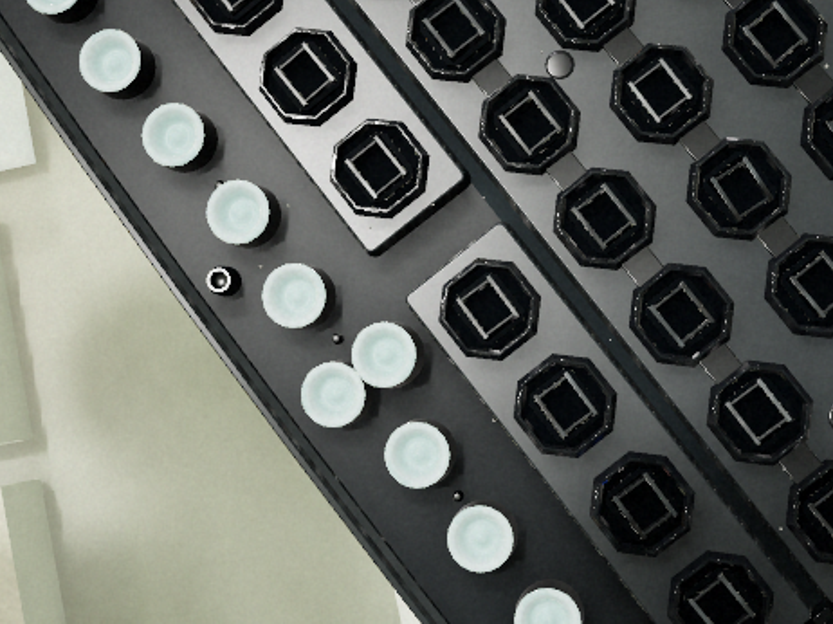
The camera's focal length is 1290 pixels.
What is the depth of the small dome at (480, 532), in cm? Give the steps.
Real size ≈ 1.0 cm
Edge pixels: (480, 504), (480, 571)
Size in pixels = 571 − 504 = 67 px
Distance = focal length × real size ÷ size in pixels = 1290 × 1.0 ÷ 67 = 19.3 cm
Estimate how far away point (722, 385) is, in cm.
19.5
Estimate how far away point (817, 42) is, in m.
0.196
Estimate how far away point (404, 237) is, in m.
0.206
